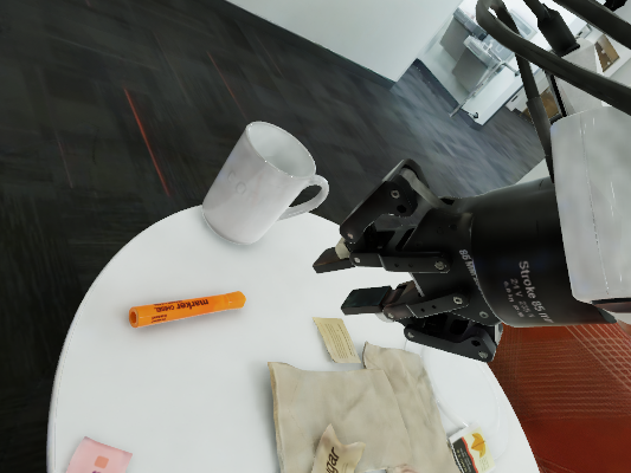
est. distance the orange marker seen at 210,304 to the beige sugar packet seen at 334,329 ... 7 in
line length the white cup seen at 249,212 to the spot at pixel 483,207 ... 13 in
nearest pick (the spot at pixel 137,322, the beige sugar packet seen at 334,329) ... The spot at pixel 137,322
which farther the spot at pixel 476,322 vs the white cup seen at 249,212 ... The white cup seen at 249,212
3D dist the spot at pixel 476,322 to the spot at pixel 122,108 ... 75 in
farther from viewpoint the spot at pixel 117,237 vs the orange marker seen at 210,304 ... The spot at pixel 117,237
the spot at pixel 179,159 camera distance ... 74 in
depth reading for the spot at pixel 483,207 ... 9 in
